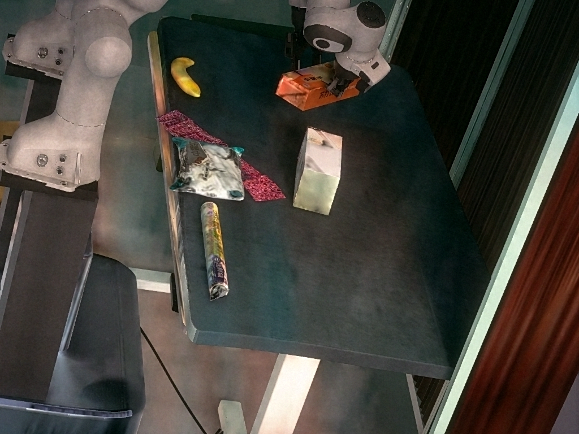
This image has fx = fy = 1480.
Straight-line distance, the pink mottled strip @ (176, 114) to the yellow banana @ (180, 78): 0.16 m.
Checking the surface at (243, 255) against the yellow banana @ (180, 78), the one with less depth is the surface at (243, 255).
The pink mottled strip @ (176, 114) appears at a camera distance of 3.58 m.
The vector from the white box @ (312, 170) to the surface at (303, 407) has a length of 0.90 m.
